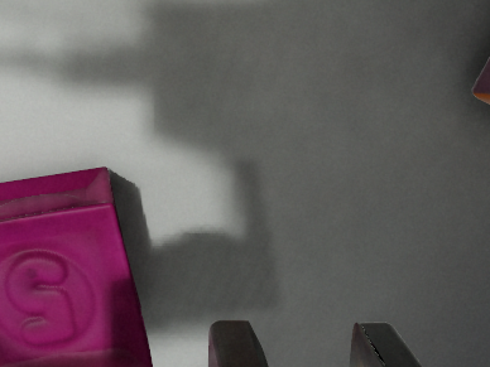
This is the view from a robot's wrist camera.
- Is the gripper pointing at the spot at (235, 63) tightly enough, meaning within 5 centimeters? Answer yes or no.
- Yes.
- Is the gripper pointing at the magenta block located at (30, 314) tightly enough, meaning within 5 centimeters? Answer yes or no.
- No.
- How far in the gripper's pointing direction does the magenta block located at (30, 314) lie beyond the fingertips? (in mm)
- ~96 millimeters.
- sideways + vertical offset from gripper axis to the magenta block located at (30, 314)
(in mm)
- 61 millimeters to the left, 30 millimeters down.
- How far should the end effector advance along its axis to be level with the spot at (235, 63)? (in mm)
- ~146 millimeters.
